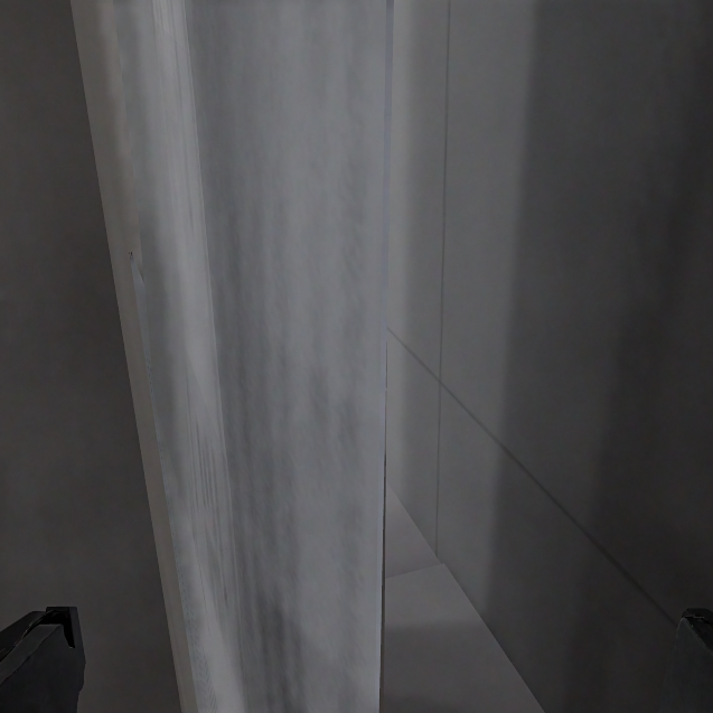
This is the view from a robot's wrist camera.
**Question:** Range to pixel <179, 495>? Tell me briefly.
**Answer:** Maybe 19.6 cm.

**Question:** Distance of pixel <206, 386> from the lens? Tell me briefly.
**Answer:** Its depth is about 12.0 cm.

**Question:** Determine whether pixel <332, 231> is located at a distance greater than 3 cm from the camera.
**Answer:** Yes

